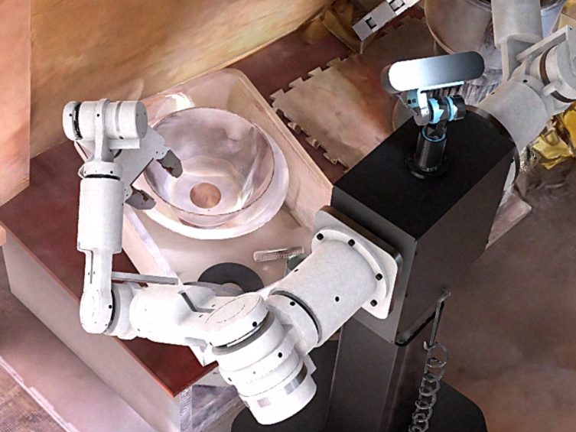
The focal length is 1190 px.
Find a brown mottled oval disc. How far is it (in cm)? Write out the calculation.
Position in the image: (207, 192)
Opposite edges: (189, 195), (221, 195)
Size in the image = 221 - 189 = 32 px
Real size ≈ 7.0 cm
Distance from the camera = focal length · real size / size in the image = 1190 · 7.0 / 32 = 260.3 cm
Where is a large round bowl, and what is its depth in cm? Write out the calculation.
Position in the image: (209, 137)
Opposite edges: (163, 117), (251, 205)
Size in the image = √((251 - 163)² + (205 - 117)²) = 124 px
Real size ≈ 27.0 cm
Distance from the camera = focal length · real size / size in the image = 1190 · 27.0 / 124 = 259.1 cm
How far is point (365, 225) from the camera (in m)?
1.88
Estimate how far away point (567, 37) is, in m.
2.15
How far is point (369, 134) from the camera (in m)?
3.07
